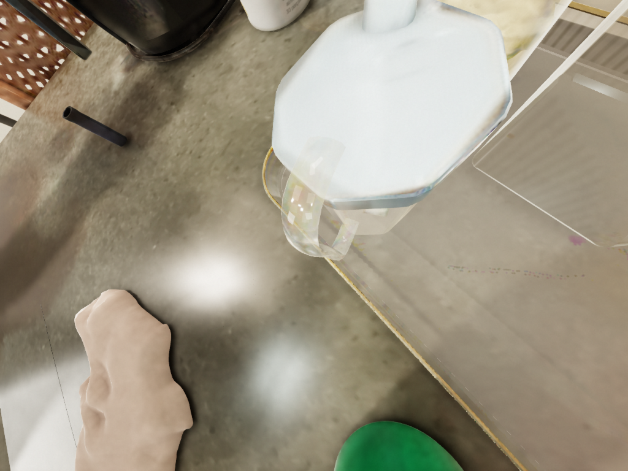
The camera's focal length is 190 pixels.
estimated 3D distance, the small dark tube near (72, 111) to the spot at (114, 30) (cm)	14
the small dark tube near (72, 111) depth value (cm)	24
camera range to the spot at (156, 201) (cm)	25
the pinkish-brown cloth near (134, 376) or the small clear container near (305, 169) in front	small clear container
estimated 3D distance, the small clear container near (305, 169) to the pinkish-brown cloth near (134, 376) (cm)	27
the spot at (144, 451) vs the spot at (114, 30) farther	spot at (114, 30)
further back: the spot at (238, 421) or the spot at (287, 95)	spot at (238, 421)
